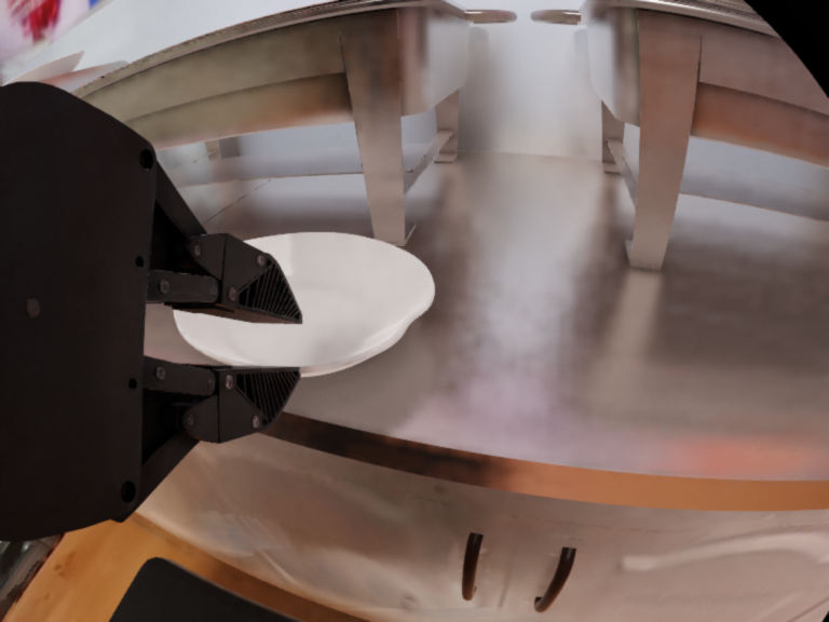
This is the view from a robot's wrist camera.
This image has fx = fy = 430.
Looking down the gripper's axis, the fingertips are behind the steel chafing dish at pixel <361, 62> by 5 cm.
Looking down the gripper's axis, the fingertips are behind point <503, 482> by 2 cm.
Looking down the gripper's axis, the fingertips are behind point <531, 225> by 19 cm.
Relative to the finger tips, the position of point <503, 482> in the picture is lower.
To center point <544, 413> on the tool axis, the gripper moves 13 cm right and 3 cm down.
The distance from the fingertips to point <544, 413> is 13 cm.
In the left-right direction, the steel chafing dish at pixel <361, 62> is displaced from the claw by 2 cm right.
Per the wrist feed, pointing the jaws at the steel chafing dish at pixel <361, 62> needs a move up.
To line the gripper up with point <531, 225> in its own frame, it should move 15 cm right and 12 cm up.
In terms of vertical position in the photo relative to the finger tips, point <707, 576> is further down.
